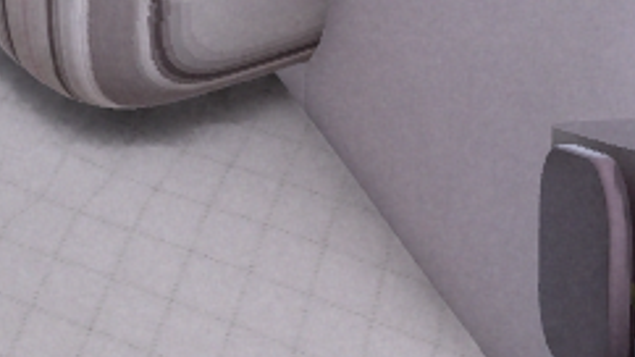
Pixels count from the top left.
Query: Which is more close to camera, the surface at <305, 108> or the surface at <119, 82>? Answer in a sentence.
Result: Looking at the surface at <305, 108> and the surface at <119, 82>, what sits nearer the lens is the surface at <119, 82>.
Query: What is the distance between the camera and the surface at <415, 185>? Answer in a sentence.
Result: The distance between the lens and the surface at <415, 185> is 53cm.
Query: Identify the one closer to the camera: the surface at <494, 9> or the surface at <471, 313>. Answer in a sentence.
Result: Of the surface at <471, 313> and the surface at <494, 9>, the one nearer the lens is the surface at <494, 9>.
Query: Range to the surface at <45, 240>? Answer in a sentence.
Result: The picture puts the surface at <45, 240> at a depth of 56cm.
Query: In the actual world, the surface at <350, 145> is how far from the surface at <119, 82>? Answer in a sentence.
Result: The distance of the surface at <350, 145> from the surface at <119, 82> is about 14cm.
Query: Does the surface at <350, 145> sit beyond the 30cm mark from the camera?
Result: yes
